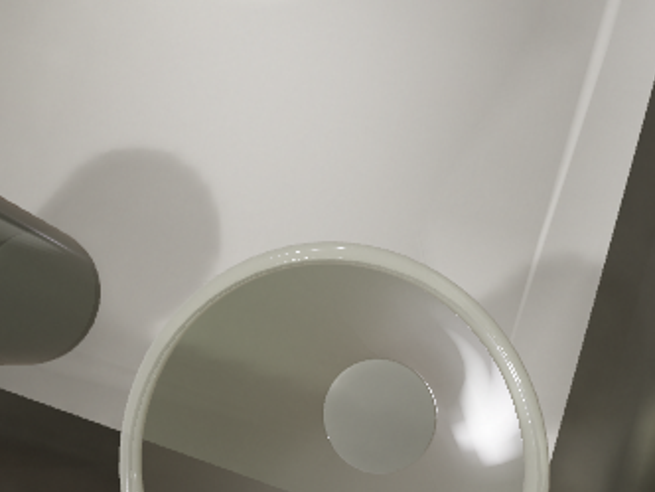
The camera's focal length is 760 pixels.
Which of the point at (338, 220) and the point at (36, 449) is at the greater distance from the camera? Between the point at (338, 220) and the point at (36, 449), the one lying at greater depth is the point at (338, 220).
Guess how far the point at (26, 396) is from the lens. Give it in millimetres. Looking through the camera, the point at (26, 396) is about 274 mm away.
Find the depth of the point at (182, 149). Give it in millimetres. Looking through the camera, the point at (182, 149) is about 294 mm away.
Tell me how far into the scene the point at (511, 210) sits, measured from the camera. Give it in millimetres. The estimated depth of the point at (511, 210) from the camera is 277 mm.
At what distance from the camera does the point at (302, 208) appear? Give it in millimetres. The distance from the camera to the point at (302, 208) is 285 mm.
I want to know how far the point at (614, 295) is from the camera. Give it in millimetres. Along the camera's viewing axis, the point at (614, 295) is 251 mm out.
